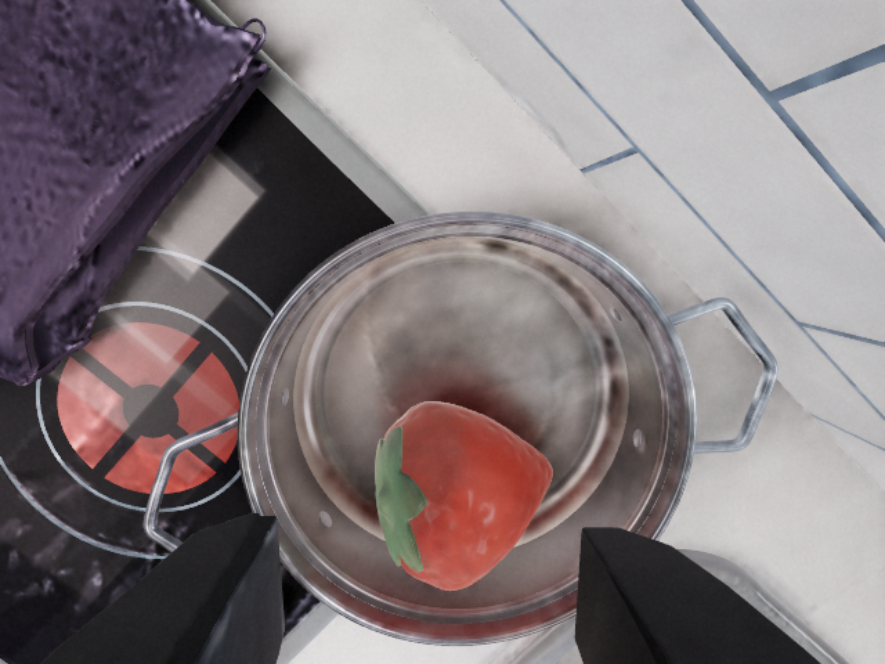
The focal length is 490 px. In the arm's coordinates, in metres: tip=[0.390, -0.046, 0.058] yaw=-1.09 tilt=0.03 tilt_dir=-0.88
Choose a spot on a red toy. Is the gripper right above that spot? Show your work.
Red toy: at (473, 487)
Where the gripper would land: (437, 517)
Error right in the image ≈ 0.008 m
Error up in the image ≈ 0.006 m
Image right, in the arm's axes = (cos(yaw), sin(yaw)) = (cos(-1.09), sin(-1.09)) = (0.462, -0.887)
Image up, in the arm's axes = (-sin(yaw), cos(yaw)) = (0.887, 0.462)
Move = error right × image right + error up × image up = 0.008 × (0.462, -0.887) + 0.006 × (0.887, 0.462) = (0.009, -0.004) m
New position = tip + move = (0.390, -0.046) + (0.009, -0.004) = (0.399, -0.050) m
Length of the move = √(0.009² + (-0.004)²) = 0.010 m
Lined up (within 0.02 m)? 0.010 < 0.02, so yes
